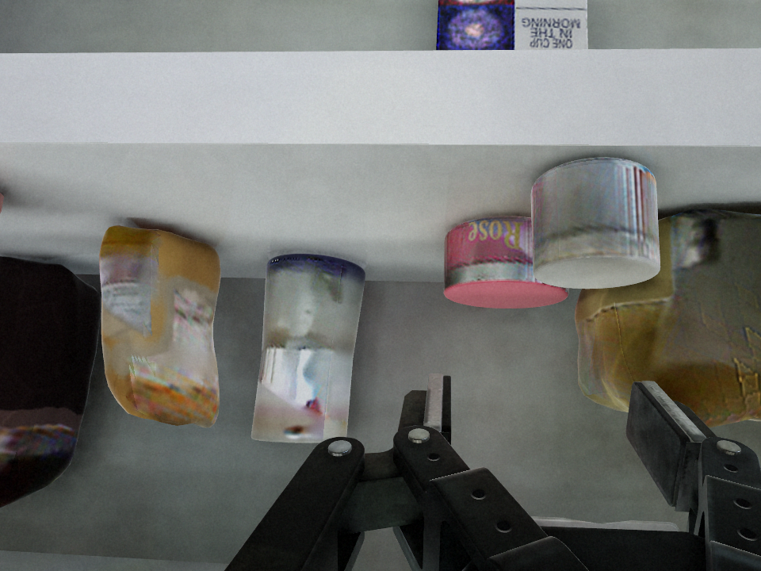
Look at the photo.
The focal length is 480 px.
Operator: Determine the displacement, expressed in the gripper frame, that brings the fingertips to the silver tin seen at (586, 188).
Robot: 1.7 centimetres right / 7.2 centimetres up / 1.9 centimetres forward
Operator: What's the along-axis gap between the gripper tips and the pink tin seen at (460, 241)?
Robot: Approximately 8.2 centimetres
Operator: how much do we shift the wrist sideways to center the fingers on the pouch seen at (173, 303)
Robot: 17.3 centimetres left
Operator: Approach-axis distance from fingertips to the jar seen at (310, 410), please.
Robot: Approximately 10.5 centimetres
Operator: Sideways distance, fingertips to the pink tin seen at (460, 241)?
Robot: 2.6 centimetres left
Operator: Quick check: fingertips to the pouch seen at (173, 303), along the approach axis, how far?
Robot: Approximately 8.1 centimetres
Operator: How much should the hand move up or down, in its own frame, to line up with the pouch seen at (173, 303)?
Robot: 1.2 centimetres up
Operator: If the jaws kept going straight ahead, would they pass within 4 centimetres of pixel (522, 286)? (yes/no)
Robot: Yes
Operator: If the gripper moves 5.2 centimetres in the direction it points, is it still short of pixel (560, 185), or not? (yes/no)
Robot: No
